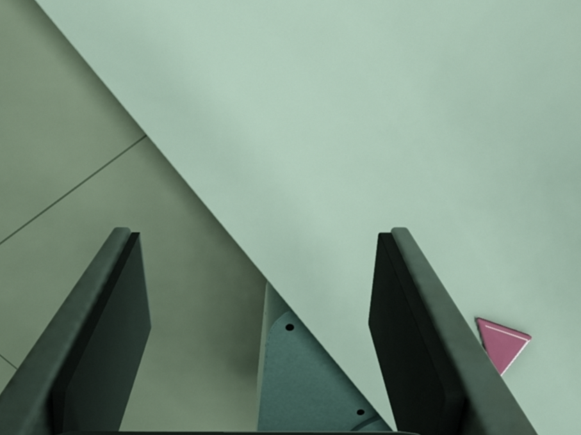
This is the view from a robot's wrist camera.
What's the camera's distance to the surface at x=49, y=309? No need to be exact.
roughly 111 cm
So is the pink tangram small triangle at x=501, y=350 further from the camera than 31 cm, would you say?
no
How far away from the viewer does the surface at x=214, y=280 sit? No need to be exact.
roughly 109 cm
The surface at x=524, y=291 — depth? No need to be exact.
roughly 23 cm
